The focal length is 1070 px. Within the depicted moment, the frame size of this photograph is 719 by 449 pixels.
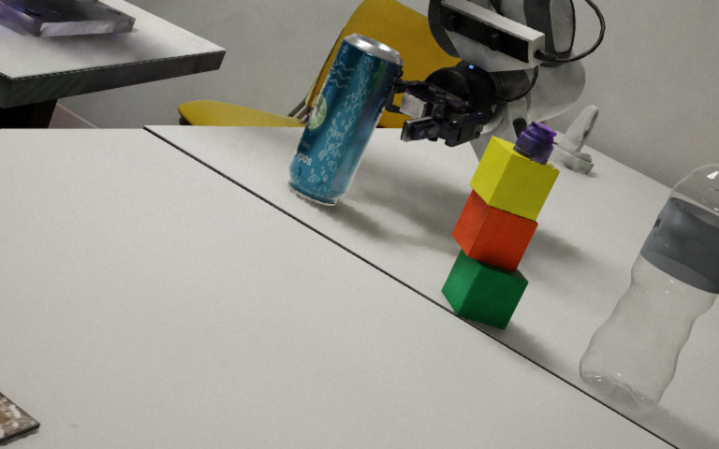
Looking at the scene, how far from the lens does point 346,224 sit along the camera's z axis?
3.450ft

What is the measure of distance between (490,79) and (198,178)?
14.53 inches

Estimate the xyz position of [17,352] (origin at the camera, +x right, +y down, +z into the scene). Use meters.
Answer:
(-0.184, 0.069, 0.575)

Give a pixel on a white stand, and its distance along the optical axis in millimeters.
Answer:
(577, 160), 1958 millimeters

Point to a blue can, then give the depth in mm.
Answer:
(345, 95), 1036 mm

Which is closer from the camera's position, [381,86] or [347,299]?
[347,299]

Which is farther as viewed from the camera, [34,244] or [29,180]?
[29,180]

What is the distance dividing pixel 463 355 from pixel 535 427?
96mm

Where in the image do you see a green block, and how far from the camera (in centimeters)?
(497, 297), 93.5 centimeters

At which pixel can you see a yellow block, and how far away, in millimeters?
(502,180), 905 millimeters

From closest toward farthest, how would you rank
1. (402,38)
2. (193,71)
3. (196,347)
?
1. (196,347)
2. (193,71)
3. (402,38)

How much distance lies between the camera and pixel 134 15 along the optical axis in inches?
59.64

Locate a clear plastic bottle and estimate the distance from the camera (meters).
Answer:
[631,340], 0.880 meters

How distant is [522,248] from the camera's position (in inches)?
36.89

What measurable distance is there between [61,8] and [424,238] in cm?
52.4

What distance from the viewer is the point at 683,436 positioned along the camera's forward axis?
0.892m

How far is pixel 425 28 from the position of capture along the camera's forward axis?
7.880ft

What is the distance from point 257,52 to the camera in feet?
9.288

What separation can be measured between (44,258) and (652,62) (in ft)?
6.362

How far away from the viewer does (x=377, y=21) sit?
2447 mm

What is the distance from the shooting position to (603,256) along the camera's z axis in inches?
55.16

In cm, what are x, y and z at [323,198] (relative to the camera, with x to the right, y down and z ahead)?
(-3.6, -2.6, 107.5)

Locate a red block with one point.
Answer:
(490,233)
